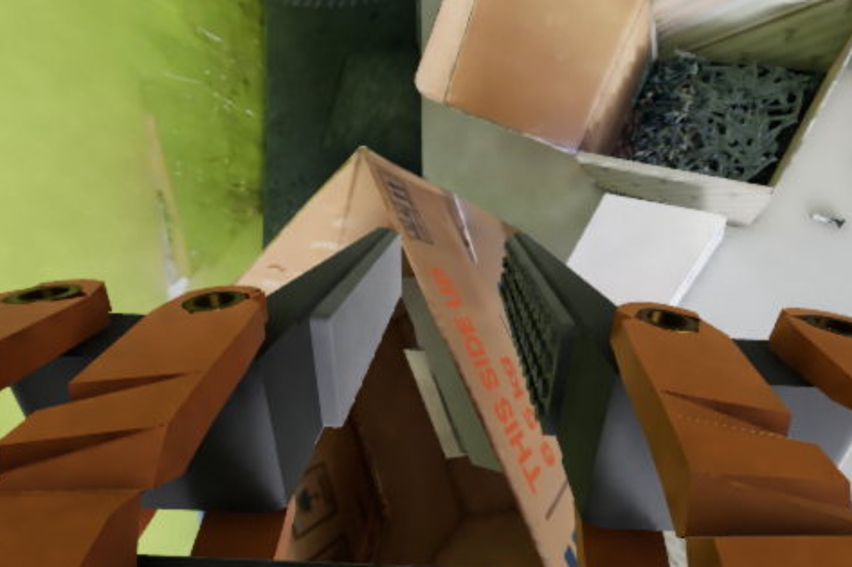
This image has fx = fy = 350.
Relative to my fingertips, how far to the side is the open cardboard box @ 548,87?
A: 7.1 centimetres to the left B: 7.1 centimetres to the right
B
What about the spot at pixel 393,465, within 20 centimetres of the jaw tips?
A: No B: Yes
A
How far laterally do the gripper fingers have to travel to be aligned with the spot at pixel 404,290?
A: 4.5 centimetres to the right B: 4.5 centimetres to the left
B
Straight-line distance, gripper fingertips to the spot at pixel 725,186?
A: 22.0 centimetres B: 46.6 centimetres C: 32.0 centimetres D: 15.1 centimetres
A
From the hand camera, give the open cardboard box @ 548,87's vertical offset from the gripper centerline.
A: 8.3 centimetres down B: 8.3 centimetres up
B
Does pointing the jaws straight at the spot at pixel 404,290 require an upward or a downward shift in the gripper camera image?
A: down B: up
A
